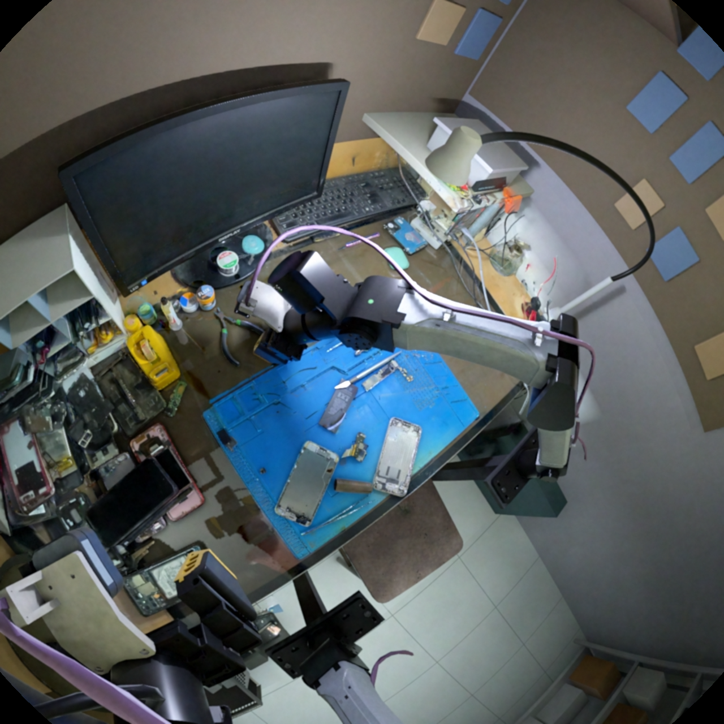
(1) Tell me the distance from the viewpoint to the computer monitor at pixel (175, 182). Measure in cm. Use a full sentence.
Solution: The estimated depth of the computer monitor at pixel (175, 182) from the camera is 36.5cm.
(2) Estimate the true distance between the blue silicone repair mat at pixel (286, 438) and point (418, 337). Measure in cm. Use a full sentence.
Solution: The distance of the blue silicone repair mat at pixel (286, 438) from point (418, 337) is about 30.6cm.
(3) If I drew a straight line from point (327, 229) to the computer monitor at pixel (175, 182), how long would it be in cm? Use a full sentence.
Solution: The 3D distance between point (327, 229) and the computer monitor at pixel (175, 182) comes to 23.6cm.
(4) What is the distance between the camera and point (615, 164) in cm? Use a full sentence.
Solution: The distance between the lens and point (615, 164) is 46.7cm.
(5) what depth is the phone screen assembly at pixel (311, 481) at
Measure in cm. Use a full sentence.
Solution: The camera sees the phone screen assembly at pixel (311, 481) at a depth of 51.9cm.
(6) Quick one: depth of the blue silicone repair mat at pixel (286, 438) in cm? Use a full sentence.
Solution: In camera coordinates, the blue silicone repair mat at pixel (286, 438) has a depth of 53.5cm.
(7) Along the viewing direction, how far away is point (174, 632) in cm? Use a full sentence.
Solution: Looking through the camera, point (174, 632) is about 11.1cm away.
